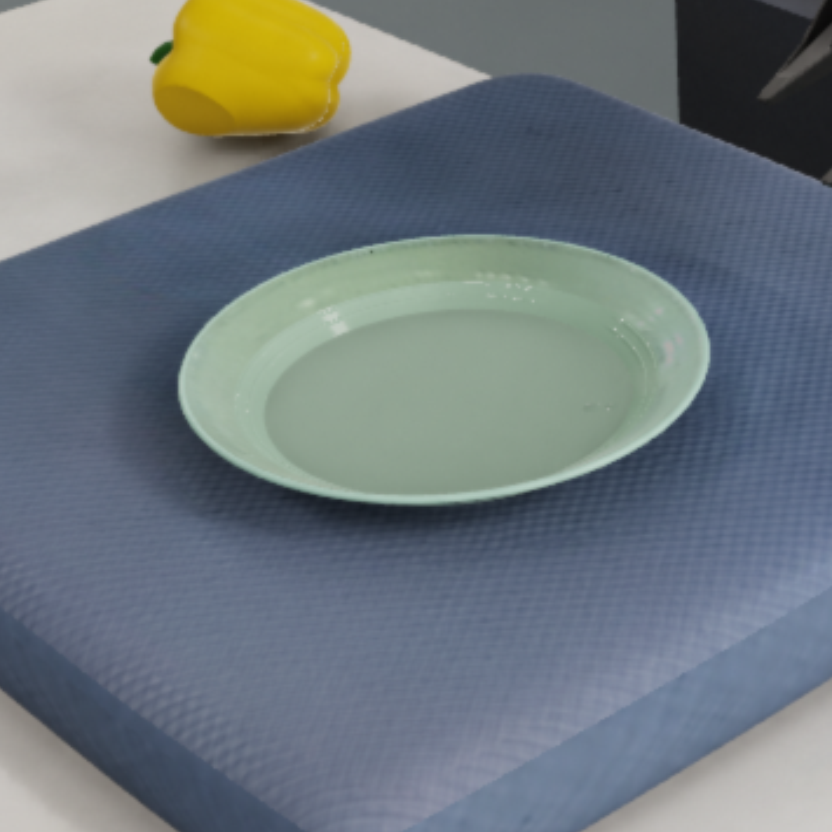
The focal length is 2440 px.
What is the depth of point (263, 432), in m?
0.92
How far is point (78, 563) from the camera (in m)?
0.85
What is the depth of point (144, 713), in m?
0.79
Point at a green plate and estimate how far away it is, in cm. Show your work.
Location: (587, 345)
Endpoints: (180, 370), (707, 370)
Apparent size = 707 - 180 = 527 px
Physical size: about 20.0 cm
Distance from the camera = focal length * physical size / apparent size = 2440 * 20.0 / 527 = 92.6 cm
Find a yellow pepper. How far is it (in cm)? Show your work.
Location: (216, 78)
Endpoints: (173, 32), (334, 112)
Apparent size = sqrt((334 - 173)^2 + (112 - 32)^2) = 180 px
Physical size: about 9.4 cm
Distance from the camera = focal length * physical size / apparent size = 2440 * 9.4 / 180 = 127.4 cm
